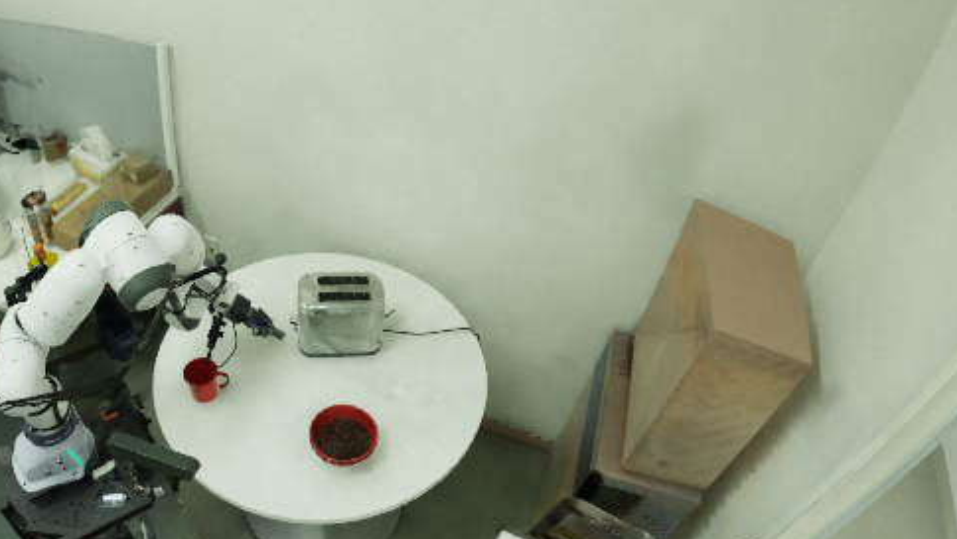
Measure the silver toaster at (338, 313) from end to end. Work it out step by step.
Actual span: about 22.8 cm
Endpoints: (338, 272), (338, 357)
Apparent span = 357 - 272 = 85 px
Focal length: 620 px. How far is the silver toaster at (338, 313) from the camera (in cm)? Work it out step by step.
Depth = focal length * actual span / apparent span = 620 * 22.8 / 85 = 166.3 cm
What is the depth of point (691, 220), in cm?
152.4
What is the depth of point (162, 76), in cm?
168.7
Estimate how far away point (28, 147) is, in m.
2.020
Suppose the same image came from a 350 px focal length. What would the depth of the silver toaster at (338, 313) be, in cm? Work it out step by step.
Depth = focal length * actual span / apparent span = 350 * 22.8 / 85 = 93.9 cm
